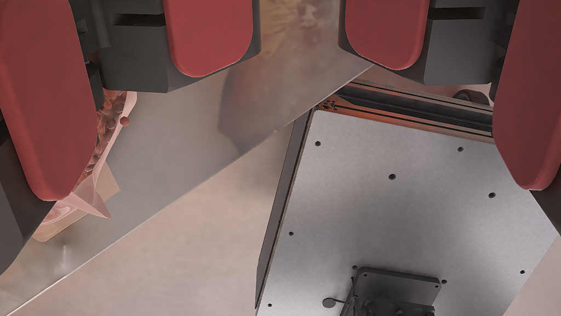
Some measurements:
- distance from camera to the surface at [374, 174], in m? Answer in a sentence.
- The distance from the camera to the surface at [374, 174] comes out to 0.806 m.
- how far behind the surface at [92, 127], depth-wise, is the surface at [431, 195], in m? Answer in a sentence.
- Relative to the surface at [92, 127], the surface at [431, 195] is further back by 0.738 m.
- The surface at [537, 165] vs the surface at [301, 186]: is the first one nearer the camera? Yes or no?
- yes
- Next, the distance between the surface at [374, 174] and the surface at [301, 186]. Give it in m. Answer in a sentence.
- In the real scene, the surface at [374, 174] and the surface at [301, 186] are separated by 0.129 m, point to point.
- Are the camera and the surface at [520, 72] more than 0.1 m apart? Yes or no?
- no
- How far is the surface at [549, 15] from where the picture was taken, in m? Answer in a sentence.
- In camera coordinates, the surface at [549, 15] has a depth of 0.072 m.
